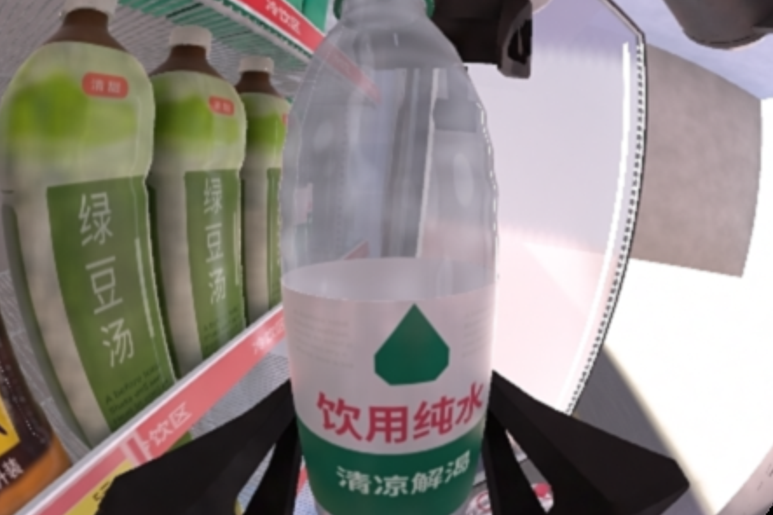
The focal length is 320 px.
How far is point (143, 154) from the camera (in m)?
0.122
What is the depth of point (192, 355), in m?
0.182
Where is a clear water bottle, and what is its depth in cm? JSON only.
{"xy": [376, 184], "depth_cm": 6.2}
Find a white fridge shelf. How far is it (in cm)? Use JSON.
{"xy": [217, 7], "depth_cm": 13.7}
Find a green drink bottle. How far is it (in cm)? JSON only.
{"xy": [95, 276], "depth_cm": 10.3}
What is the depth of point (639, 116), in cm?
76.5
